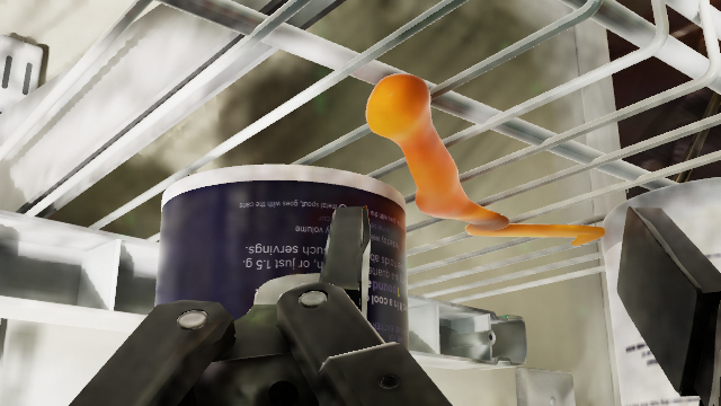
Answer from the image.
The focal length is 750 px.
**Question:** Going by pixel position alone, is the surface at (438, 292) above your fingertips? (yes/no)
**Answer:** No.

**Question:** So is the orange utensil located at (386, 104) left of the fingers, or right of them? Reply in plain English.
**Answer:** To bring the tool in line with the orange utensil located at (386, 104), nudge it left.

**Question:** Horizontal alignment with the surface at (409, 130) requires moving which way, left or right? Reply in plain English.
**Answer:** Horizontally, the surface at (409, 130) is offset from the gripper to the left.

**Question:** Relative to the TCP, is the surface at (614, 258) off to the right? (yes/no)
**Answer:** yes

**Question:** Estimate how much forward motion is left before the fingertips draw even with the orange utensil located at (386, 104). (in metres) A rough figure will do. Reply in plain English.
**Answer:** For the fingertips to be even with the orange utensil located at (386, 104), the arm must advance 0.02 metres.

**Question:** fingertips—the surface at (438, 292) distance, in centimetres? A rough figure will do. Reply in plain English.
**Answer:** The Euclidean distance from the gripper fingertips to the surface at (438, 292) is 27 centimetres.

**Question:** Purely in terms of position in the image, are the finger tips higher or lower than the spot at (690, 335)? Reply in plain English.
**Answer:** The finger tips are higher in the image.

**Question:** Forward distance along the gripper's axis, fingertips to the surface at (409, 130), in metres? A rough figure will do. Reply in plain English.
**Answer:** Depth-wise, along the approach, the surface at (409, 130) lies in front of the fingers by 0.03 metres.

